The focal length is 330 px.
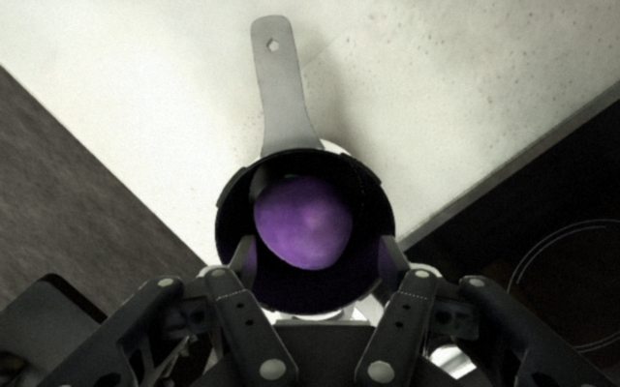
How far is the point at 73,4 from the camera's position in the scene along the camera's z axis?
0.240 metres

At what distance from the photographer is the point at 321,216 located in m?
0.228

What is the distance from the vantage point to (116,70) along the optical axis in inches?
9.96

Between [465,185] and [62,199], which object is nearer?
[465,185]

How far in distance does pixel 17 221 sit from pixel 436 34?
5.084ft

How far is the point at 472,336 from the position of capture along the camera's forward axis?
0.398 ft

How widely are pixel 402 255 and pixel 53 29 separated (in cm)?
29.2

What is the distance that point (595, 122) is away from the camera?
0.261m

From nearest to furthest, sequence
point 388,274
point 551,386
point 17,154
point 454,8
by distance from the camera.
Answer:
point 551,386, point 388,274, point 454,8, point 17,154

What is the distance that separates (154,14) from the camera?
24.2cm

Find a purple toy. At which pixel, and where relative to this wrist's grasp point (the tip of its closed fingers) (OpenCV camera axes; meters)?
(313, 221), offset (-0.002, -0.010, 0.046)

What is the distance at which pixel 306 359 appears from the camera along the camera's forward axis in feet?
0.292

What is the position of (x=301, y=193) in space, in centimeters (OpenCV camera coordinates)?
(-0.6, 0.0, 23.2)

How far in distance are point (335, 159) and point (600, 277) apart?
267 mm

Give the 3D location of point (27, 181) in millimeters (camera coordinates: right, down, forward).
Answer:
(-1012, -43, 1183)

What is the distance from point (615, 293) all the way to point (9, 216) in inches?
65.71

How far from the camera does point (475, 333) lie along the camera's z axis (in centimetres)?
12.1

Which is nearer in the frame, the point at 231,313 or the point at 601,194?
the point at 231,313
